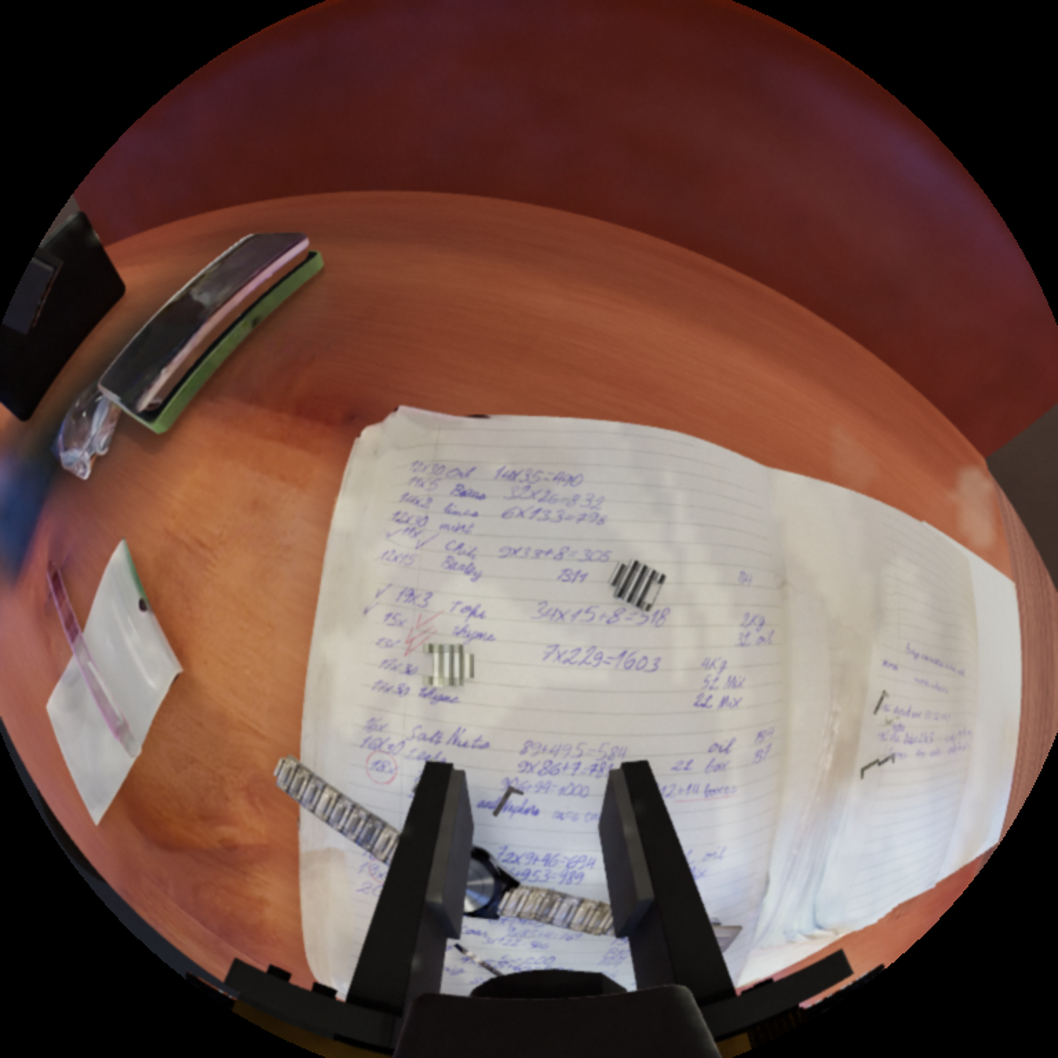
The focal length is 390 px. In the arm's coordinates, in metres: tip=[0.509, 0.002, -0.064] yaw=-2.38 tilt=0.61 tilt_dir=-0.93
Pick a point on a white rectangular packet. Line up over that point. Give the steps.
White rectangular packet: pixel (148, 679)
Spot straight below the gripper: (528, 780)
Gap right in the picture ≈ -0.158 m
Gap up in the picture ≈ 0.011 m
Picture right, in the arm's axes = (cos(yaw), sin(yaw)) = (cos(-2.38), sin(-2.38)) = (-0.724, -0.690)
Picture up, in the arm's axes = (-sin(yaw), cos(yaw)) = (0.690, -0.724)
Move = gap right · picture right + gap up · picture up = -0.158 · (-0.724, -0.690) + 0.011 · (0.690, -0.724) = (0.122, 0.101) m
Goal = tip + move = (0.509, 0.002) + (0.122, 0.101) = (0.631, 0.103) m
Distance to move = √(0.122² + 0.101²) = 0.158 m
Lined up already (within 0.02 m)? 0.158 ≥ 0.02, so no
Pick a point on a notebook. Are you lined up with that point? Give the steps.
Notebook: pixel (952, 542)
Spot straight below the gripper: (528, 780)
Gap right in the picture ≈ 0.302 m
Gap up in the picture ≈ 0.085 m
Picture right, in the arm's axes = (cos(yaw), sin(yaw)) = (cos(-2.38), sin(-2.38)) = (-0.724, -0.690)
Picture up, in the arm's axes = (-sin(yaw), cos(yaw)) = (0.690, -0.724)
Move = gap right · picture right + gap up · picture up = 0.302 · (-0.724, -0.690) + 0.085 · (0.690, -0.724) = (-0.160, -0.270) m
Goal = tip + move = (0.509, 0.002) + (-0.160, -0.270) = (0.349, -0.268) m
Distance to move = √((-0.160)² + (-0.270)²) = 0.314 m
Lined up (within 0.02 m)? 0.314 ≥ 0.02, so no
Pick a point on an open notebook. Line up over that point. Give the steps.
Open notebook: pixel (769, 653)
Spot straight below the gripper: (528, 780)
Gap right in the picture ≈ 0.087 m
Gap up in the picture ≈ 0.036 m
Picture right, in the arm's axes = (cos(yaw), sin(yaw)) = (cos(-2.38), sin(-2.38)) = (-0.724, -0.690)
Picture up, in the arm's axes = (-sin(yaw), cos(yaw)) = (0.690, -0.724)
Move = gap right · picture right + gap up · picture up = 0.087 · (-0.724, -0.690) + 0.036 · (0.690, -0.724) = (-0.038, -0.086) m
Goal = tip + move = (0.509, 0.002) + (-0.038, -0.086) = (0.471, -0.084) m
Distance to move = √((-0.038)² + (-0.086)²) = 0.094 m
Lined up already (within 0.02 m)? 0.094 ≥ 0.02, so no
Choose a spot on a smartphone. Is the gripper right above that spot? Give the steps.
Smartphone: pixel (193, 318)
Spot straight below the gripper: (528, 780)
Gap right in the picture ≈ -0.196 m
Gap up in the picture ≈ 0.198 m
Picture right, in the arm's axes = (cos(yaw), sin(yaw)) = (cos(-2.38), sin(-2.38)) = (-0.724, -0.690)
Picture up, in the arm's axes = (-sin(yaw), cos(yaw)) = (0.690, -0.724)
Move = gap right · picture right + gap up · picture up = -0.196 · (-0.724, -0.690) + 0.198 · (0.690, -0.724) = (0.279, -0.008) m
Goal = tip + move = (0.509, 0.002) + (0.279, -0.008) = (0.788, -0.006) m
Distance to move = √(0.279² + (-0.008)²) = 0.279 m
Lined up (within 0.02 m)? 0.279 ≥ 0.02, so no
